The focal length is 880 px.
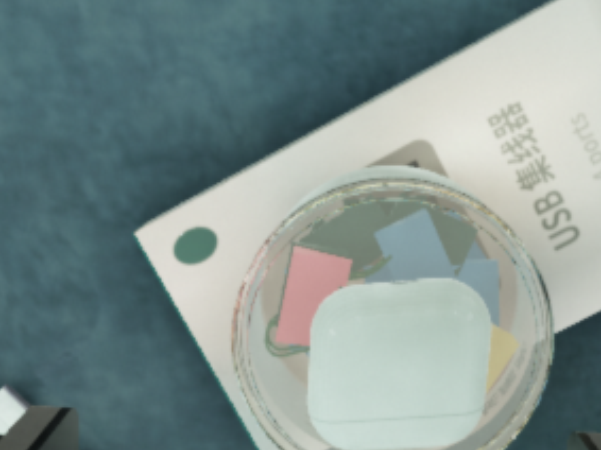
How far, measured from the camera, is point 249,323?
27.5cm

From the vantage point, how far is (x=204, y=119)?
0.34 m

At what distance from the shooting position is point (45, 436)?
130 millimetres

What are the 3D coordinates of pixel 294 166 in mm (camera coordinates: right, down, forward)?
(-2, -21, 323)

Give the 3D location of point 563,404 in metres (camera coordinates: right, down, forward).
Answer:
(0.109, 0.074, 0.359)

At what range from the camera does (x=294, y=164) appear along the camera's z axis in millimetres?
323

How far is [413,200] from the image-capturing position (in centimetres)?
26.7

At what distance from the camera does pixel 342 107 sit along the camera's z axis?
0.34 metres

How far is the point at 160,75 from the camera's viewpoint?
34.2 centimetres

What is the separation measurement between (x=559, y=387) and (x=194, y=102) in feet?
0.62

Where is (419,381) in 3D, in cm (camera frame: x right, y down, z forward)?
(3.5, 4.6, 25.5)

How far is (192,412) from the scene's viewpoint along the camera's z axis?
36.5 cm

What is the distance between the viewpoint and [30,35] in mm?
341
